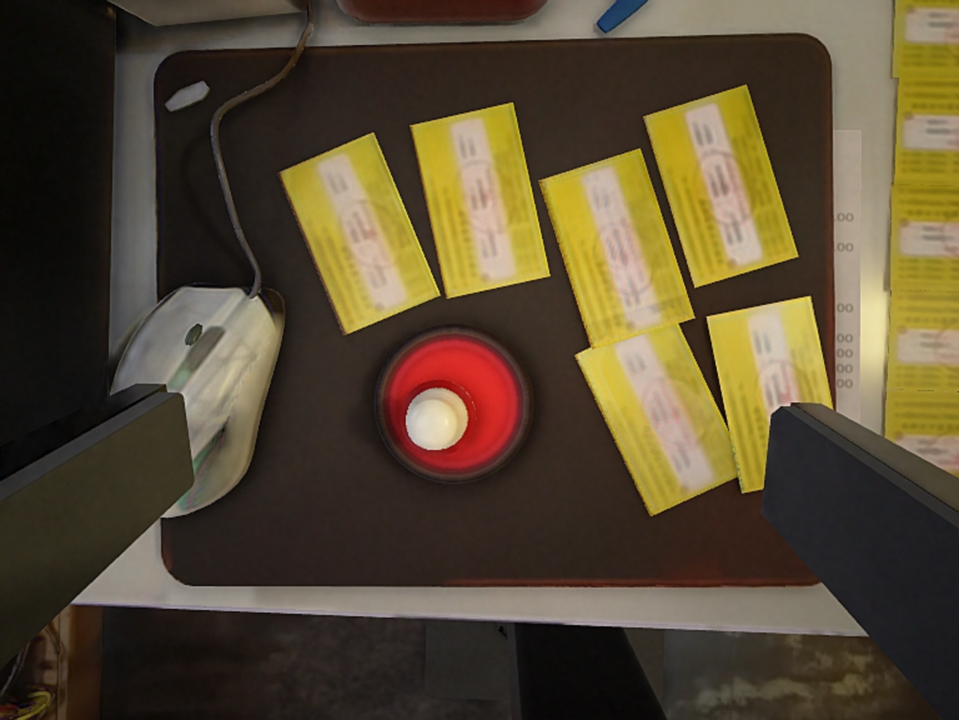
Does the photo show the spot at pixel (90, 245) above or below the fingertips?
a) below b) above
b) above
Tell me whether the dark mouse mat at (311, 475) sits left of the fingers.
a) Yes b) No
a) Yes
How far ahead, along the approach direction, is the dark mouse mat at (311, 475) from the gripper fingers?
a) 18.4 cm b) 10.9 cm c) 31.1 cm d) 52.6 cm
a) 18.4 cm
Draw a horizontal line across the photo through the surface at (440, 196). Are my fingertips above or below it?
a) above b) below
b) below
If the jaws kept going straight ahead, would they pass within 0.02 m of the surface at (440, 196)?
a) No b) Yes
a) No
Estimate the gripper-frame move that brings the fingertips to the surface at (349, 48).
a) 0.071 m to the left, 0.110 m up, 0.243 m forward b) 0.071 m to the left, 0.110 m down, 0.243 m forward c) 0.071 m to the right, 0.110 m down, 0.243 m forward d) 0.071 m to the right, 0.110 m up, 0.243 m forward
a) 0.071 m to the left, 0.110 m up, 0.243 m forward
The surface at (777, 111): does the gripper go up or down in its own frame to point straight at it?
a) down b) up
b) up
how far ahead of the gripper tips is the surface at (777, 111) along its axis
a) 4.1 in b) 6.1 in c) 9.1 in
c) 9.1 in
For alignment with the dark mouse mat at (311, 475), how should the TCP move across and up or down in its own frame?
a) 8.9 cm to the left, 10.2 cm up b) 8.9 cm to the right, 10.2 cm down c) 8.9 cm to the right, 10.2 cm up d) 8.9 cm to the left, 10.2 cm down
d) 8.9 cm to the left, 10.2 cm down
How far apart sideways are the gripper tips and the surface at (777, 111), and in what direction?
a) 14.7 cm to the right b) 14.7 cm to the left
a) 14.7 cm to the right
